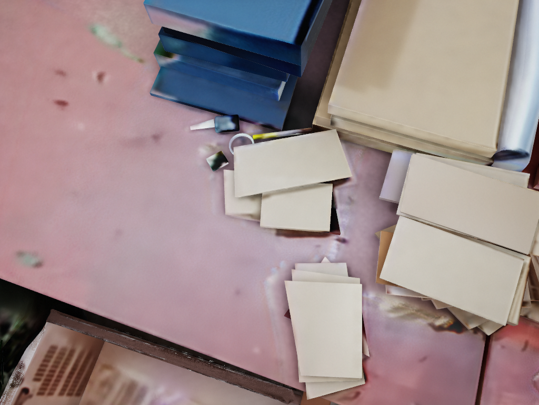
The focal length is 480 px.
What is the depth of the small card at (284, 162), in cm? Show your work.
Physical size ≈ 15.7 cm
Endpoints: (234, 172), (344, 152)
Apparent size = √((344 − 234)² + (172 − 152)²) = 112 px
Distance from the camera = focal length × physical size ÷ apparent size = 480 × 15.7 ÷ 112 = 67.3 cm
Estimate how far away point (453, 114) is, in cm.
60.9
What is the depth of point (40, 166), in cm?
72.2
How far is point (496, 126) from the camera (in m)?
0.600
